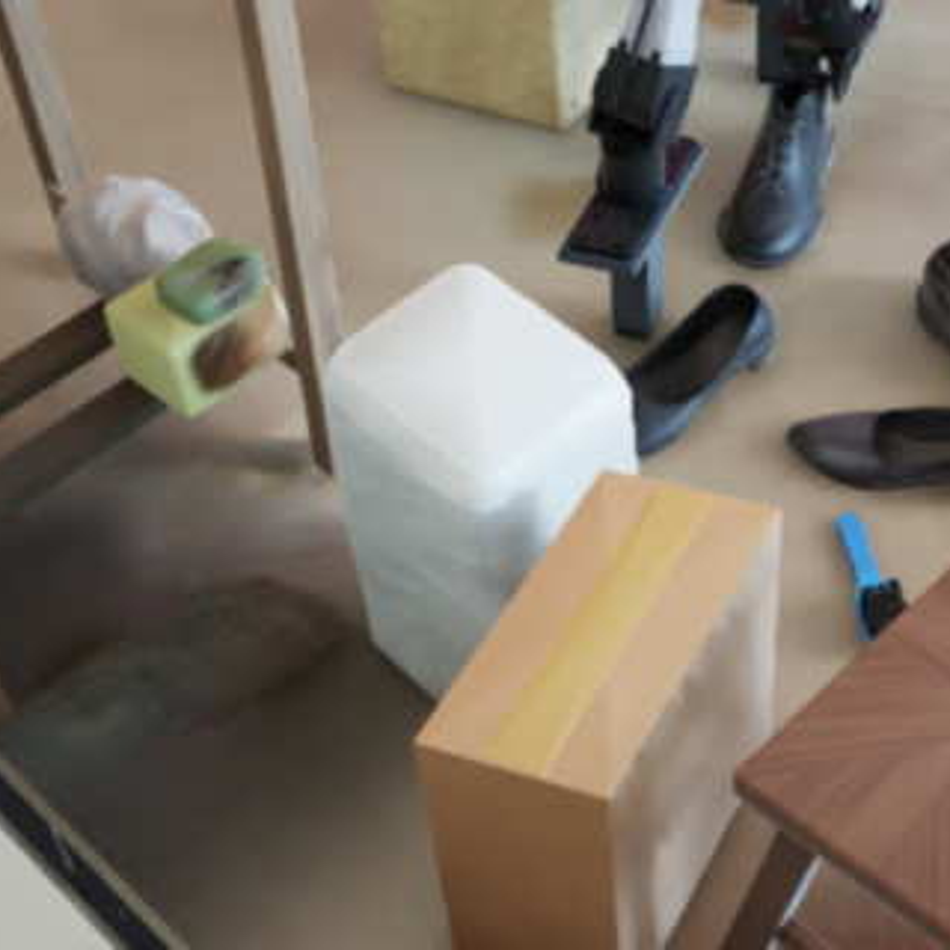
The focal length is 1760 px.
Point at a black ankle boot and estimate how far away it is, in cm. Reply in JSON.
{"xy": [797, 158], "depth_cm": 196.0}
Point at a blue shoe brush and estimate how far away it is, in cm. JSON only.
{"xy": [874, 610], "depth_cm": 155.2}
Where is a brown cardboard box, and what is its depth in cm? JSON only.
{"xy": [574, 779], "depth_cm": 113.8}
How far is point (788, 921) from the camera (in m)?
1.24
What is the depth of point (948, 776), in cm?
108.4
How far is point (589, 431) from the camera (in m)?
1.39
